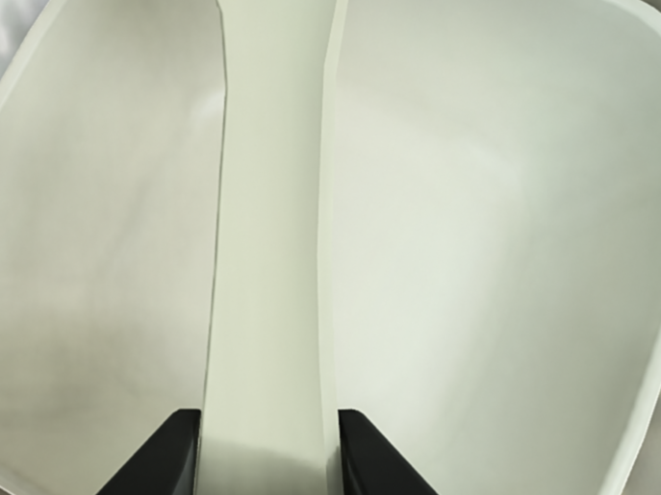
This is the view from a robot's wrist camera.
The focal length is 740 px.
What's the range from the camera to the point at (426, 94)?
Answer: 201 mm
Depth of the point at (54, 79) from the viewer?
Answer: 168 mm
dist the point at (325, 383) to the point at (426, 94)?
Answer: 140 mm
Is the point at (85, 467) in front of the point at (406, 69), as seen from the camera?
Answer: Yes
